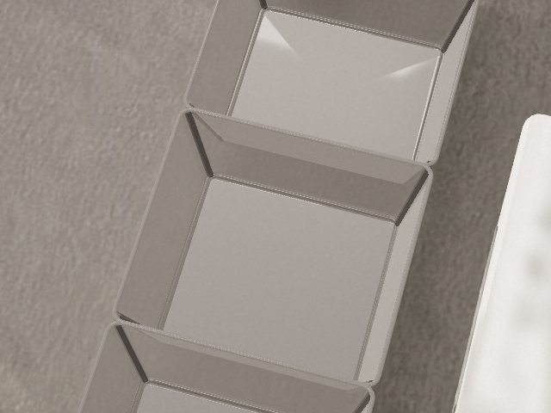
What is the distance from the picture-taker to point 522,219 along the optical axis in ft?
1.154

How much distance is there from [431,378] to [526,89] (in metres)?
0.163

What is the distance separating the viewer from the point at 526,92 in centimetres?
80.2

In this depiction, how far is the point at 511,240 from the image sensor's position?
0.350 m

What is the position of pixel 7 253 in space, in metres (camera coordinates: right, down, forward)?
(-0.133, 0.023, 0.773)

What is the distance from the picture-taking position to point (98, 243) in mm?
774

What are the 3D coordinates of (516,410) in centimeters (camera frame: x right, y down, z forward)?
(5.2, 4.4, 33.5)

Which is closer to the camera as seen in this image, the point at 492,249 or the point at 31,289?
the point at 492,249

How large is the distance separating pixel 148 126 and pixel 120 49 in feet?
0.156

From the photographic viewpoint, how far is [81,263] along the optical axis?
2.526 feet

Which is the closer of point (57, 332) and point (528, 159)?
point (528, 159)

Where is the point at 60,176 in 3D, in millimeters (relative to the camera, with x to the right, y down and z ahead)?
(-108, -15, 789)

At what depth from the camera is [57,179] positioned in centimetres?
78.8

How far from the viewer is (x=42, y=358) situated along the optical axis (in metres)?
0.752

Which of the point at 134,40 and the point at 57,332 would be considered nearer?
the point at 57,332

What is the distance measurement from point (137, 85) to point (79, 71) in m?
0.031

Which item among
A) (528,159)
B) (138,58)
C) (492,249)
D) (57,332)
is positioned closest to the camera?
(528,159)

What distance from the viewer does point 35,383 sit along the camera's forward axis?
74.6 centimetres

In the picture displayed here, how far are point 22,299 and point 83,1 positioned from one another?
16.9cm

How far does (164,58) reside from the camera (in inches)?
32.03

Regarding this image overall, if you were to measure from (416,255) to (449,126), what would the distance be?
0.239ft

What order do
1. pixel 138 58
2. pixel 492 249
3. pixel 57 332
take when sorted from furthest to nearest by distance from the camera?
1. pixel 138 58
2. pixel 57 332
3. pixel 492 249
